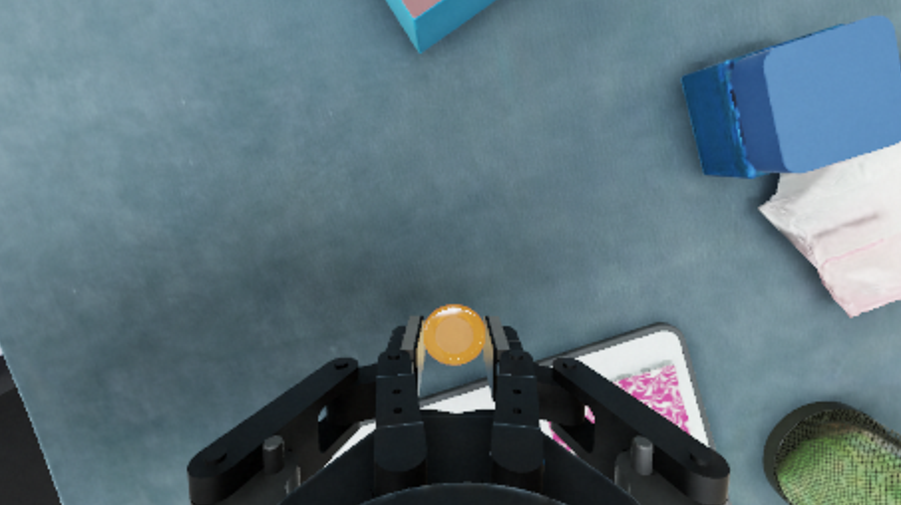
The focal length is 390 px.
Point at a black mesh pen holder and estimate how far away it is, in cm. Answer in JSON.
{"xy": [800, 416], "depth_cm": 25.6}
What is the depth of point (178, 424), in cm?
26.2
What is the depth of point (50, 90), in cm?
23.5
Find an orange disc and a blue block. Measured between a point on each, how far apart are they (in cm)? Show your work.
Orange disc: at (464, 336), depth ~ 18.5 cm
Blue block: at (820, 106), depth ~ 17.9 cm
Gap across the image ~ 19.4 cm
Depth gap = 18.5 - 17.9 = 0.6 cm
Total distance = sqrt(gap across the image**2 + depth gap**2) = sqrt(19.4**2 + 0.6**2) = 19.4 cm
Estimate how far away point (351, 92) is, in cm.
23.6
